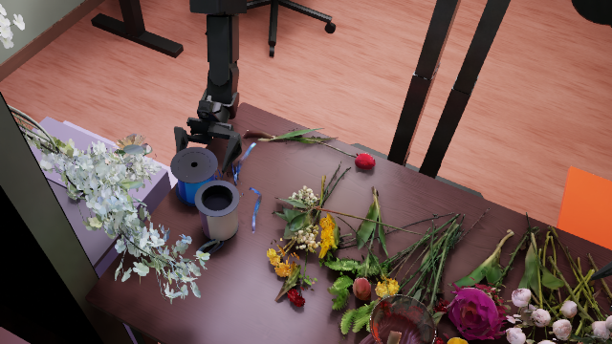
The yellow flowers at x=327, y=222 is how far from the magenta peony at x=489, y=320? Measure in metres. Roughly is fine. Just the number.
0.35
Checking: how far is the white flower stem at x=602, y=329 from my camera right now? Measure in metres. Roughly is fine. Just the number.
0.95
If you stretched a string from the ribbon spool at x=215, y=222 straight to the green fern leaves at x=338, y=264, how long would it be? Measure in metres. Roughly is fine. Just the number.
0.25
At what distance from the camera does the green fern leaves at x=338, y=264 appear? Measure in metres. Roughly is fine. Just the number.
1.03
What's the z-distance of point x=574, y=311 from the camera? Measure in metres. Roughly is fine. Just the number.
0.98
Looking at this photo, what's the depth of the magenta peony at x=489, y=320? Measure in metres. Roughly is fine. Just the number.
0.93
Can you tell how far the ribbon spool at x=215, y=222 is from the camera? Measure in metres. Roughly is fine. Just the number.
1.02
